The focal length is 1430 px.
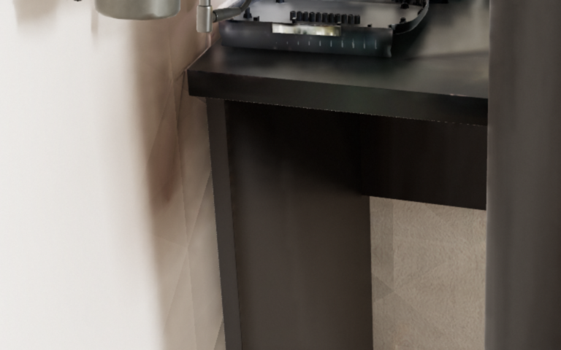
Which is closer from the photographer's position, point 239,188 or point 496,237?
point 496,237

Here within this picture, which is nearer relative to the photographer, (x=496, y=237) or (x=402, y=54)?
(x=496, y=237)

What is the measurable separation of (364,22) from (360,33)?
0.160 feet

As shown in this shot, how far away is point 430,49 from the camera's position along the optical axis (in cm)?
126.3

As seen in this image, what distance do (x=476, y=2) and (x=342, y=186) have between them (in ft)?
1.164

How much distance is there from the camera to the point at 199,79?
1248mm

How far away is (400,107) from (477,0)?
22.2 cm

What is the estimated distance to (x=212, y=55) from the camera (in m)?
1.275

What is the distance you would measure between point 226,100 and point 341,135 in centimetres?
36.6

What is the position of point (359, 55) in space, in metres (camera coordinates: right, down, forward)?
(0.069, -0.105, 1.258)

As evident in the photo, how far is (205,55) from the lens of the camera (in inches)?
50.24

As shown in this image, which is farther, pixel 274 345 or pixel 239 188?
pixel 274 345

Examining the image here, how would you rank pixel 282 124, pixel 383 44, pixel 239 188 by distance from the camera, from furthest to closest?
pixel 282 124 > pixel 239 188 > pixel 383 44

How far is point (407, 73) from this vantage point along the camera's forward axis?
121.8 centimetres

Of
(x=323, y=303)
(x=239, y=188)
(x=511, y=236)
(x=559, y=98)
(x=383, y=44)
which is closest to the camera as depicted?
(x=559, y=98)

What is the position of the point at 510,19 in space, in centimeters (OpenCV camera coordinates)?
(15.5, -10.5, 96.5)

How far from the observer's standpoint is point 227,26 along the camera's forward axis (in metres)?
1.282

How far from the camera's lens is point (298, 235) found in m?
1.512

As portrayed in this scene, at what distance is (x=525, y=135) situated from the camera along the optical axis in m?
0.989

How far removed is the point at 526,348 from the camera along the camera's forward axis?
1.064 metres

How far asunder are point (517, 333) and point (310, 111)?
49.7 cm

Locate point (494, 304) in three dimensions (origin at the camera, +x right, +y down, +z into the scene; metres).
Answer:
(0.161, 0.098, 1.081)

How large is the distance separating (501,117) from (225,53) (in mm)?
347
